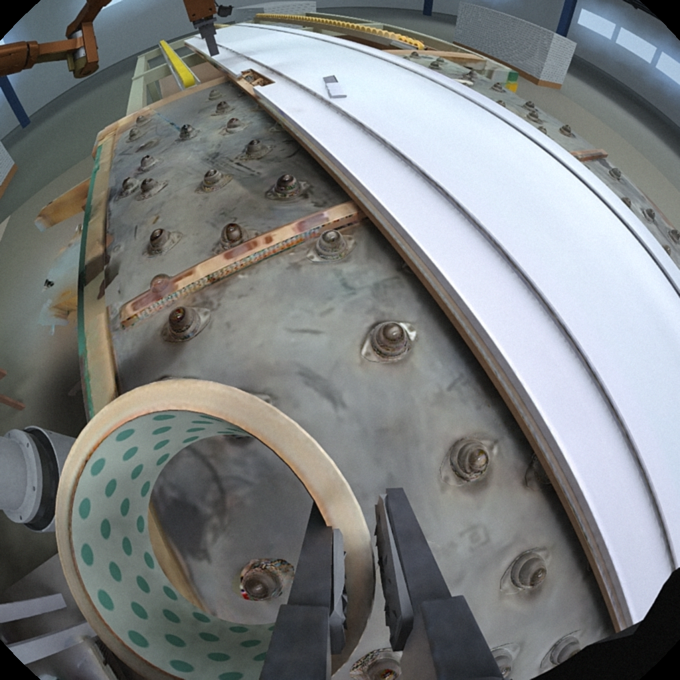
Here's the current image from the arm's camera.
> Not the pixel distance, the real one: how far is the beige masking tape roll at <198, 641> from the surface at <329, 516>?
7.2 centimeters.
> How far is the surface at <101, 201> from me, looking through this camera?
32.1 centimeters.
> quick q: the surface at <413, 431> farther from cam than the beige masking tape roll at <198, 641>?
Yes.
